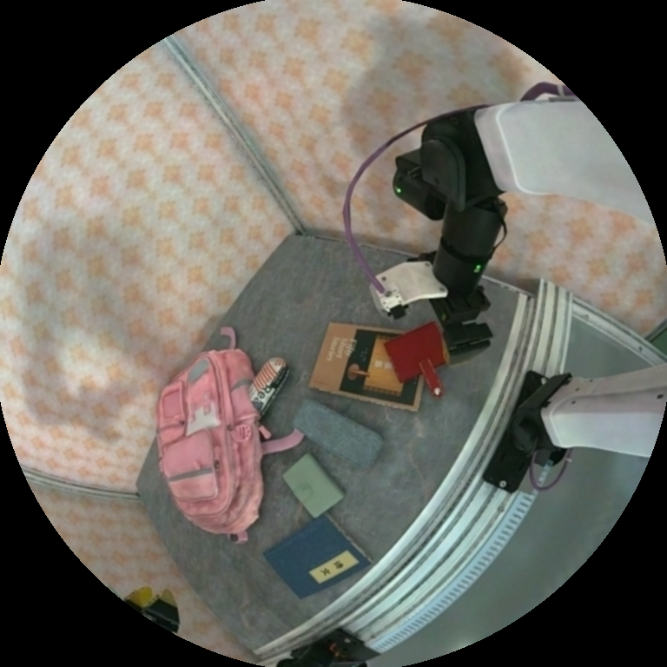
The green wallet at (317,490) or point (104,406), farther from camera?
Measured from the camera, the farther of the green wallet at (317,490) and point (104,406) is point (104,406).
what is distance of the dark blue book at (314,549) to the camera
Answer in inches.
From the lens, the dark blue book at (314,549) is about 11.3 inches away.
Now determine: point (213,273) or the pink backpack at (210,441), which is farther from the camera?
Out of point (213,273) and the pink backpack at (210,441), the one further from the camera is point (213,273).
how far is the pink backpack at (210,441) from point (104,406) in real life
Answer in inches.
Straight-line distance, point (104,406) to the pink backpack at (210,441): 16.4 inches.
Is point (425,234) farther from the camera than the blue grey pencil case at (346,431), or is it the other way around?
Of the pair point (425,234) and the blue grey pencil case at (346,431), the one farther out is point (425,234).
